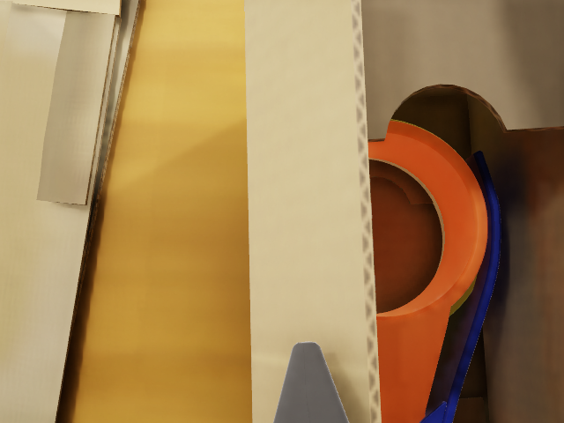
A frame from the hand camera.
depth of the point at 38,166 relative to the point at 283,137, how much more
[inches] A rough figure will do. 5 inches.
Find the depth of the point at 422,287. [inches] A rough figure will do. 11 inches.
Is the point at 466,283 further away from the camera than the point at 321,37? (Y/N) Y.
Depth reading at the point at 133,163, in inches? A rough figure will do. 12 inches.
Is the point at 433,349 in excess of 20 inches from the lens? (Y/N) N.
